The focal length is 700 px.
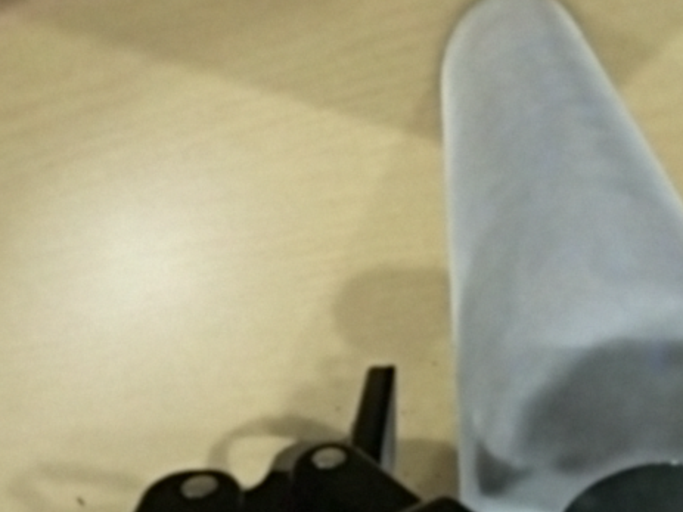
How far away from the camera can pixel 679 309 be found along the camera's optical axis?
113 mm

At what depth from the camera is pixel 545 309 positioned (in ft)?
0.405

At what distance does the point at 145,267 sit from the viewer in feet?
1.510

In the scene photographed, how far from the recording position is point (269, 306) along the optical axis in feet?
1.513

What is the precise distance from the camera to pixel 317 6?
356 millimetres

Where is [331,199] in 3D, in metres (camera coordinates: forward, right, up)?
(0.413, -0.004, 0.034)

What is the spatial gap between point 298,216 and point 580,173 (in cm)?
27.9

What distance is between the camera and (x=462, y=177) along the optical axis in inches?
8.16

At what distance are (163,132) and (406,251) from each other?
0.507 ft

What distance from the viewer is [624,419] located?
4.25 inches

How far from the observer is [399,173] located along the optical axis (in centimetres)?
39.7

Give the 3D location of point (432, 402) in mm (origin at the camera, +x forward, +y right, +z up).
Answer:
(483, 65, -99)

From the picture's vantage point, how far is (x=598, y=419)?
10.9 centimetres

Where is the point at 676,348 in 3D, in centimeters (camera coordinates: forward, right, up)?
(10.9, 5.5, -1.5)
